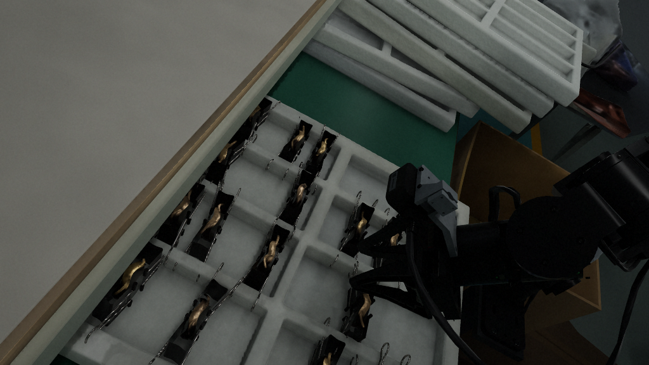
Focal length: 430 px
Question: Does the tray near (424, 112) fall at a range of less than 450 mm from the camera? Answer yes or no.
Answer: no

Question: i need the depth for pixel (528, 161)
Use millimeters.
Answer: 1074 mm

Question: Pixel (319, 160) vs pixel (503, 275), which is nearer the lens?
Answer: pixel (503, 275)

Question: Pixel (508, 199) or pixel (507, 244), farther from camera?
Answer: pixel (508, 199)

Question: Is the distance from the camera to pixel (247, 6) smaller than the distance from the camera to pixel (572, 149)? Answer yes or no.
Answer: yes

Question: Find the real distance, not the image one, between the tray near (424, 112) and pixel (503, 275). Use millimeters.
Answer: 581 mm

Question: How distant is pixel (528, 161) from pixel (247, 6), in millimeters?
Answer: 870 mm

